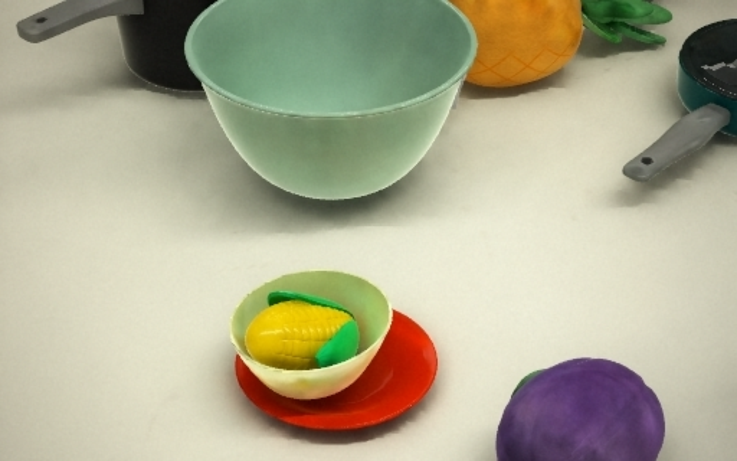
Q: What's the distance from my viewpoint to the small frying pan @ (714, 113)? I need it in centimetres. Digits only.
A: 90.6
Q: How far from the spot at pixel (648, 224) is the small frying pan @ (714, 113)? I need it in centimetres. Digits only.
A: 9.8
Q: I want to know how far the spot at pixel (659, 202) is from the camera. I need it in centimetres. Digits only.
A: 87.4
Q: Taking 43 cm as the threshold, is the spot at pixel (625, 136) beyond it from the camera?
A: Yes.
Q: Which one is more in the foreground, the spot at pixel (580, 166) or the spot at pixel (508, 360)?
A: spot at pixel (508, 360)
